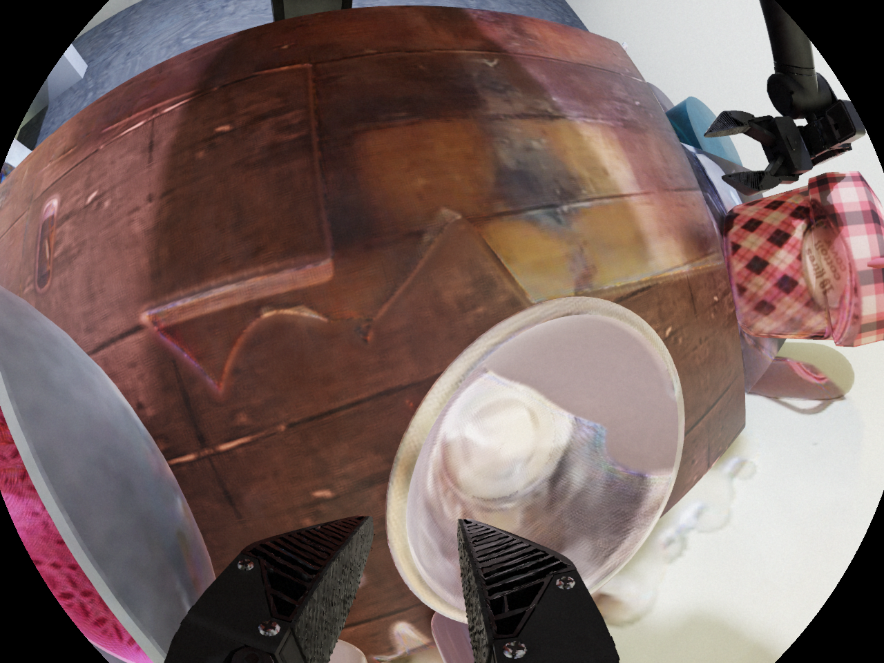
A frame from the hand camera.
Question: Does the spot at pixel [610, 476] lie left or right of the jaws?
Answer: Right for the spot at pixel [610, 476].

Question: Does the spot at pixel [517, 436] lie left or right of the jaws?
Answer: Right for the spot at pixel [517, 436].

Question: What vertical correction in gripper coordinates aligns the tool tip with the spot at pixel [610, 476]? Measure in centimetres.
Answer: It's 2.2 centimetres down in the gripper's frame.

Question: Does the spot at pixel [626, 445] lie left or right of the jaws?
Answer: Right for the spot at pixel [626, 445].

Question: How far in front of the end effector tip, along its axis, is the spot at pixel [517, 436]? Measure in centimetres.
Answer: About 10.4 centimetres.

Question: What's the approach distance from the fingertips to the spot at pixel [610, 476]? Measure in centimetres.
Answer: 7.9 centimetres ahead.

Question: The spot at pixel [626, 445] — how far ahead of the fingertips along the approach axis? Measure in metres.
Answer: It's 0.076 metres.

